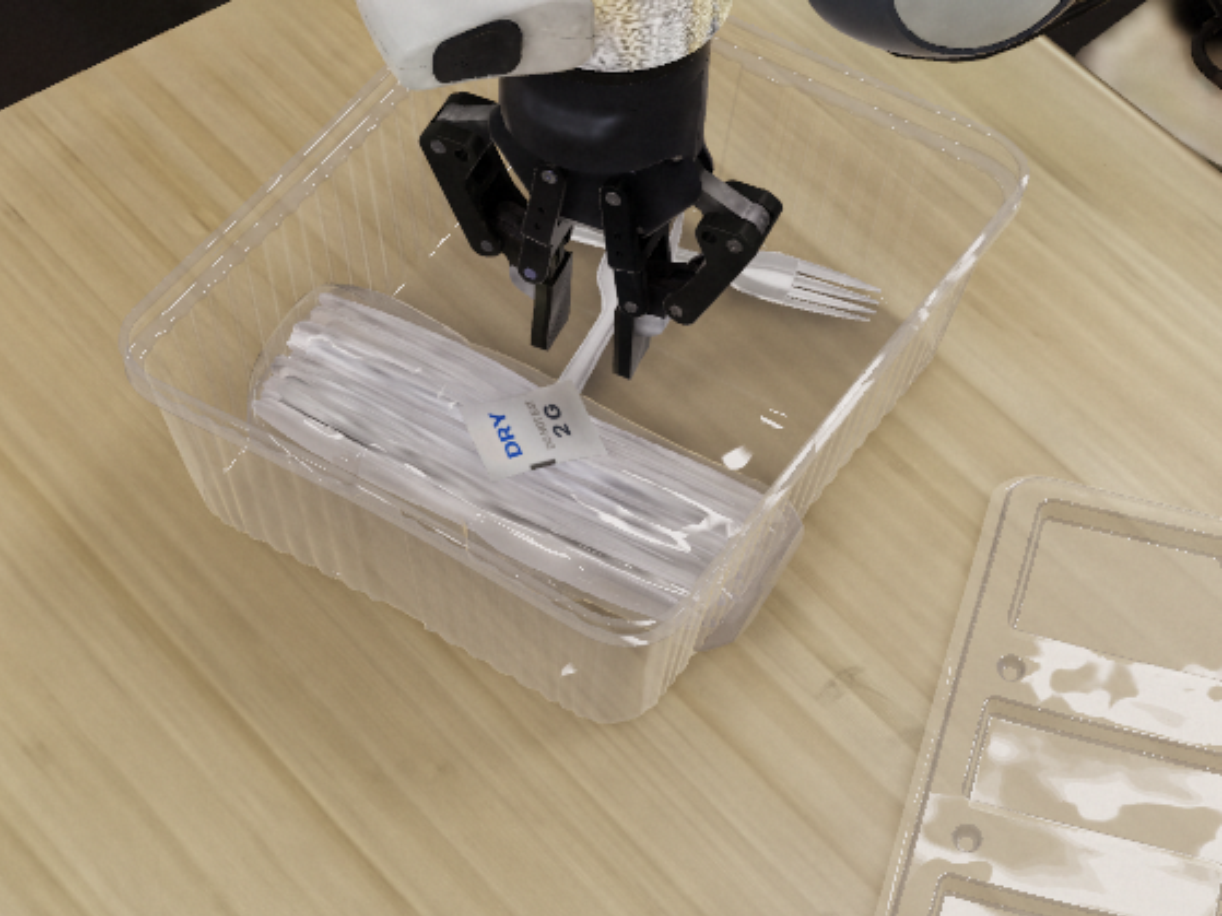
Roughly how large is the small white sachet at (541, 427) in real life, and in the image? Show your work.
Physical span ~ 4.5 cm
Edges: (474, 444), (590, 415)
Span in pixels = sqrt((590 - 474)**2 + (444 - 415)**2) = 120 px
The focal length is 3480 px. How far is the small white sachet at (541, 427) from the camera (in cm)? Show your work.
Depth = focal length * physical span / span in pixels = 3480 * 4.5 / 120 = 130.5 cm
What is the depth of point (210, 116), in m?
1.45
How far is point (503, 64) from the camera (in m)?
1.17
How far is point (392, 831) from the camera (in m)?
1.22
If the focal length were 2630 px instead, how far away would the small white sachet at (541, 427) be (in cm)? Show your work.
Depth = focal length * physical span / span in pixels = 2630 * 4.5 / 120 = 98.6 cm
